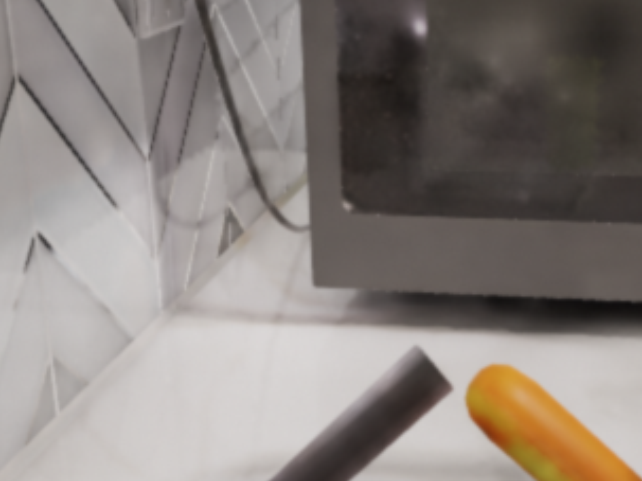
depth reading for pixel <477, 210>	76 cm
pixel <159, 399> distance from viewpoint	71 cm
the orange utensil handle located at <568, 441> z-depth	24 cm
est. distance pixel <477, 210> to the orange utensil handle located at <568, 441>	52 cm
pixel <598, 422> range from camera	65 cm
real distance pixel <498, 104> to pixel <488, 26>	5 cm
